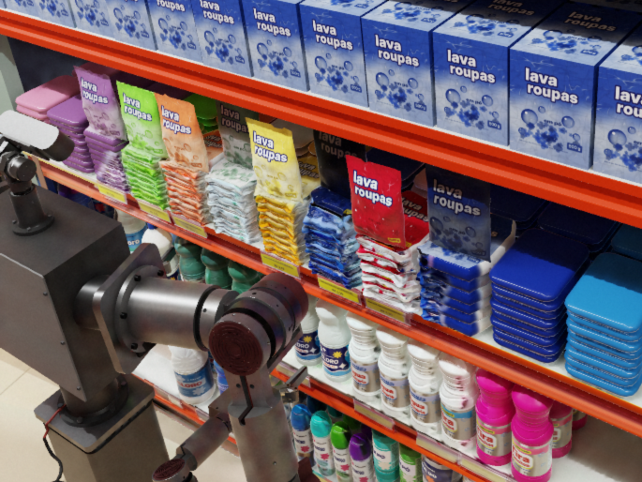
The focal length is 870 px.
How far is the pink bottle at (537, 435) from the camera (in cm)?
163.4
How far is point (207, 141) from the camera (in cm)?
201.3
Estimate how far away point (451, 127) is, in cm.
139.5
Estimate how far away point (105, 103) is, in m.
2.00
